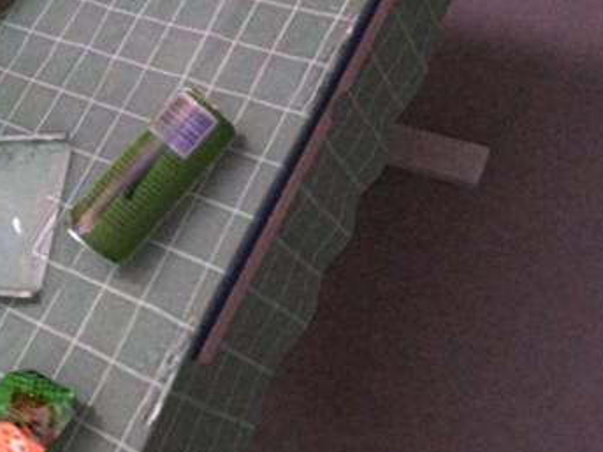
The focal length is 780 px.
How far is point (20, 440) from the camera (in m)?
0.54
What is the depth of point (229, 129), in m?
0.61
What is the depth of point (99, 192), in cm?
59.1
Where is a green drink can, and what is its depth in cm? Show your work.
Pixel: (171, 162)
Endpoints: (86, 248), (216, 106)
Apparent size = √((216 − 86)² + (248 − 106)²) = 193 px
Physical size ≈ 14.5 cm
Distance from the camera = focal length × physical size / apparent size = 780 × 14.5 / 193 = 58.6 cm
